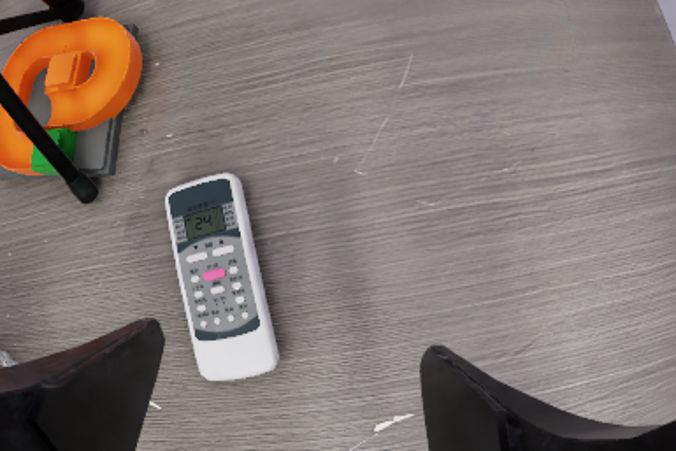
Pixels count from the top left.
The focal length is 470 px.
Relative to the end effector, the grey plate seen at (93,162) falls on the left.
Right now, the white remote control seen at (234,316) is sixteen centimetres from the gripper tips.
The remaining forward travel before the fingers are even with the grey plate seen at (93,162) is eighteen centimetres.
The approach depth from the fingertips to the surface at (474,71) is about twenty-two centimetres.
Judging by eye, the surface at (596,125) is twenty-nine centimetres from the camera.
